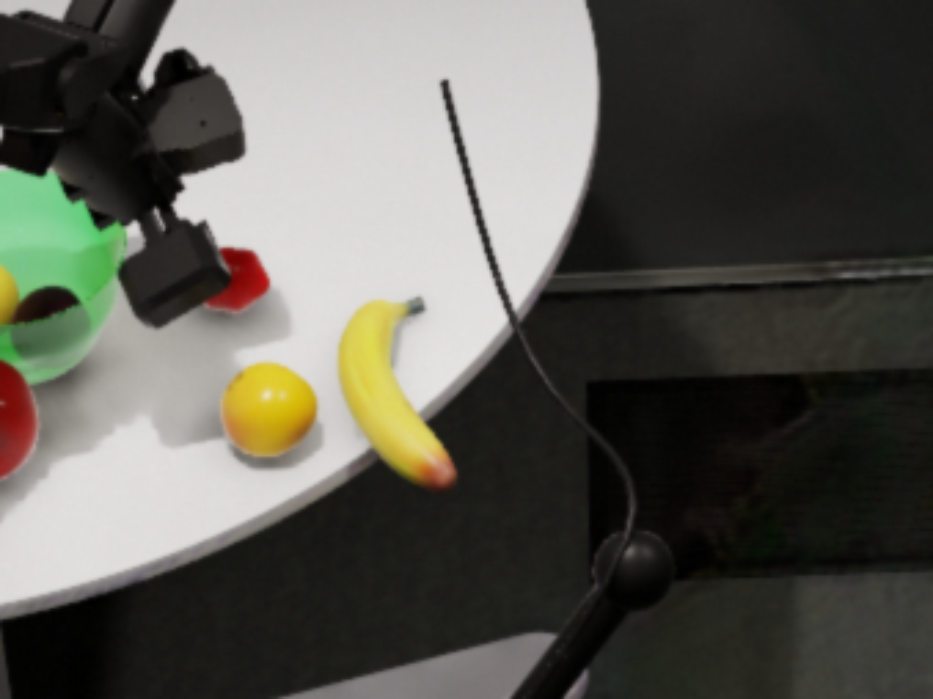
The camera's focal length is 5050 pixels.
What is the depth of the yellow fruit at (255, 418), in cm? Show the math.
True size ≈ 5.9 cm
Opposite edges: (232, 442), (299, 375)
Apparent size = √((299 - 232)² + (442 - 375)²) = 95 px
Depth = focal length × true size / apparent size = 5050 × 5.9 / 95 = 313.6 cm
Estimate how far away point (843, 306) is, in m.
4.352
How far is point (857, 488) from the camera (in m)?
4.182
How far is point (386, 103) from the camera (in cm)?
342.4
